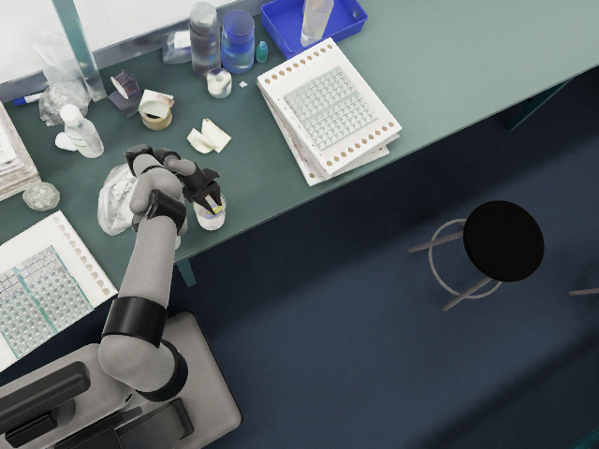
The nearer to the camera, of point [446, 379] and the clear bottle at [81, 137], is the clear bottle at [81, 137].
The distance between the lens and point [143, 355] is 0.73 meters.
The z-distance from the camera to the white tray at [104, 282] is 1.34 meters.
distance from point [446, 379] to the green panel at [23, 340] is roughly 1.65 meters
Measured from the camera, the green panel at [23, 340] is 1.26 meters away.
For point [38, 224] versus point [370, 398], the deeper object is point [370, 398].
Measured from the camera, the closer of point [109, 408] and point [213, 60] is point [109, 408].
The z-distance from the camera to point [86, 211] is 1.40 meters.
